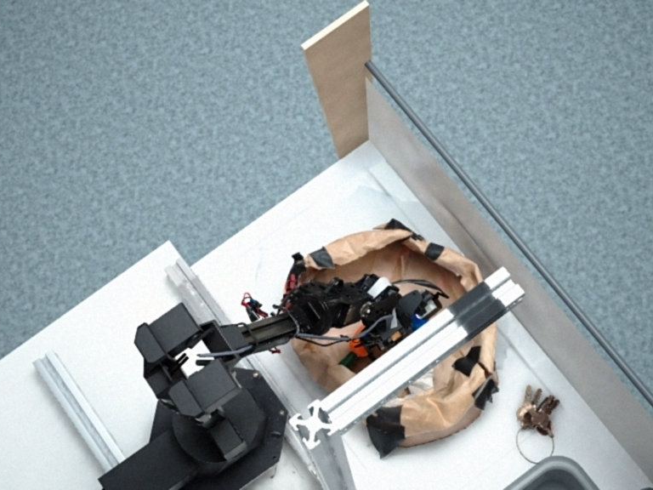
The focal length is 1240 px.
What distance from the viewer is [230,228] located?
7.931 feet

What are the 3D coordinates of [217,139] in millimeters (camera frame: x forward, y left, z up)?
(2475, 219, 212)

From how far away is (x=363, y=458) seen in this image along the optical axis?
5.038ft

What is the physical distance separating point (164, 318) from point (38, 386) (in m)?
0.483

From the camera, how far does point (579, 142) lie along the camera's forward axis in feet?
7.976

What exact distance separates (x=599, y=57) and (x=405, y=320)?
123.4 cm

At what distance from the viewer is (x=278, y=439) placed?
1510 millimetres

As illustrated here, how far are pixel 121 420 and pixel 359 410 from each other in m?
0.634

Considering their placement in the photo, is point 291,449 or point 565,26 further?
point 565,26

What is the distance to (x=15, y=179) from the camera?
2.473m

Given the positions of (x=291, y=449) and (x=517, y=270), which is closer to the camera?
(x=517, y=270)

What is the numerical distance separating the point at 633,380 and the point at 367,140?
52.1 centimetres

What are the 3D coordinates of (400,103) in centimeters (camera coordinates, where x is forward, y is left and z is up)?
(141.9, -8.4, 16.2)

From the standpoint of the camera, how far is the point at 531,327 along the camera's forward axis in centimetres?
153.6

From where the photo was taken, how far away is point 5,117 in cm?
251.5

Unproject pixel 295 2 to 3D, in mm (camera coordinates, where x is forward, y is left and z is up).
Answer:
(2556, 64, 500)

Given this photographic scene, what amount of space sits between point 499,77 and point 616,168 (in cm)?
29.3

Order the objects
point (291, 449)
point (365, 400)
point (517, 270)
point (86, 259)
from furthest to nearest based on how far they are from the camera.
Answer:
1. point (86, 259)
2. point (291, 449)
3. point (517, 270)
4. point (365, 400)

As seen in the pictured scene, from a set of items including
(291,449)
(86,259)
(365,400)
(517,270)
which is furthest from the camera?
(86,259)

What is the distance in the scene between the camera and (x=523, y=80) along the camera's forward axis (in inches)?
97.51

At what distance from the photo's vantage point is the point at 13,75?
2.543 m

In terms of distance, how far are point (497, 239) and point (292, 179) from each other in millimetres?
1063

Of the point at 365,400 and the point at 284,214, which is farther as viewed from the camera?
the point at 284,214
